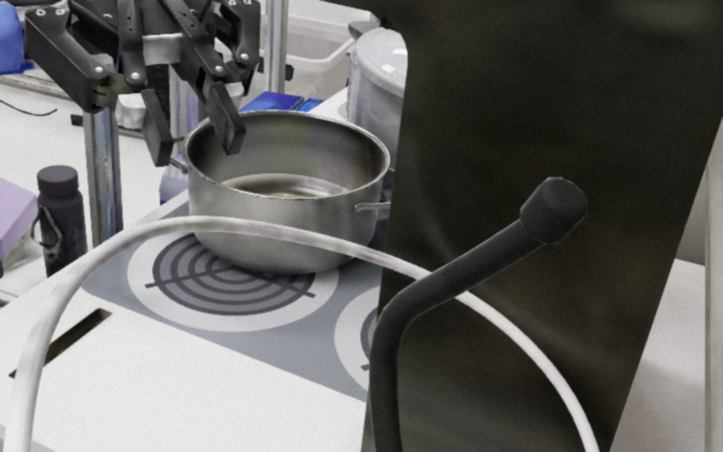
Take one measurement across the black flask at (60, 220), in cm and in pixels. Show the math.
Physical size ≈ 8.9 cm
Edges: (32, 223), (84, 218)
Size in the image = √((84 − 32)² + (223 − 218)²) = 52 px
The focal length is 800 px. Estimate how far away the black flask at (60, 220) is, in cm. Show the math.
Distance from the camera = focal length × physical size ÷ size in the image = 800 × 8.9 ÷ 52 = 136.9 cm
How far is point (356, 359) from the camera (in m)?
0.396
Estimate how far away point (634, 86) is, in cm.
22.8
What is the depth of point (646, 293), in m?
0.254
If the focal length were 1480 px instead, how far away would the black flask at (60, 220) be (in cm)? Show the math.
Distance from the camera = focal length × physical size ÷ size in the image = 1480 × 8.9 ÷ 52 = 253.3 cm
